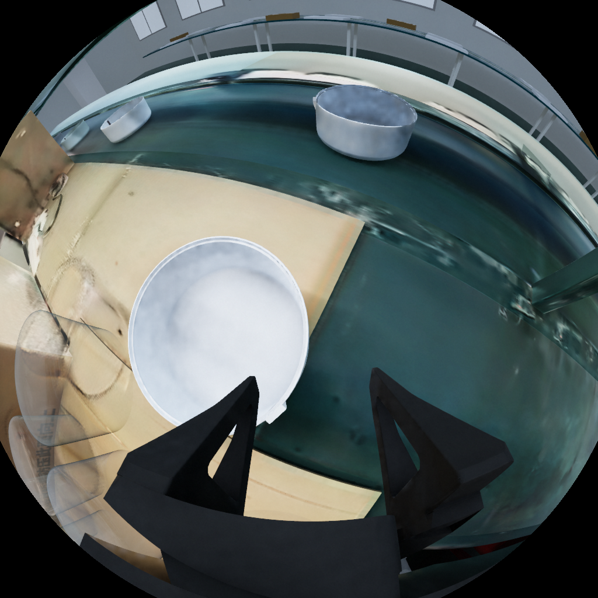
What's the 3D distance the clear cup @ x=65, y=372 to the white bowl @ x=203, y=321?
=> 0.172 m
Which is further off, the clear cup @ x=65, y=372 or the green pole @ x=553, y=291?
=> the green pole
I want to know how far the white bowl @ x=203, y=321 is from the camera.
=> 0.250 m
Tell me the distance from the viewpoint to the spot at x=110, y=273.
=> 0.286 m
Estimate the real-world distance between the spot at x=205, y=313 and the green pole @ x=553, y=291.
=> 0.488 m
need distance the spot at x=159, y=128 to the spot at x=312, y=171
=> 0.500 m
